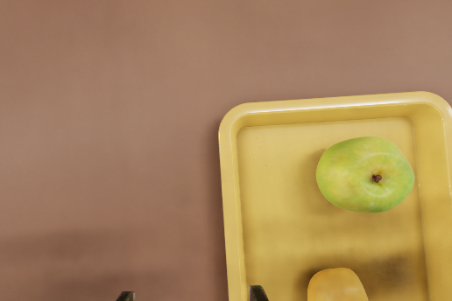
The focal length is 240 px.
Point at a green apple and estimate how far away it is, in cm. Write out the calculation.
Position in the image: (381, 186)
Edges: (365, 136), (365, 212)
Apparent size = 212 - 136 = 76 px
Physical size: about 7.6 cm
Depth = focal length * physical size / apparent size = 240 * 7.6 / 76 = 24.0 cm
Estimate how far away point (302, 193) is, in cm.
29.5
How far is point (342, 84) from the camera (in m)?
0.303
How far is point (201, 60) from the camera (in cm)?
30.9
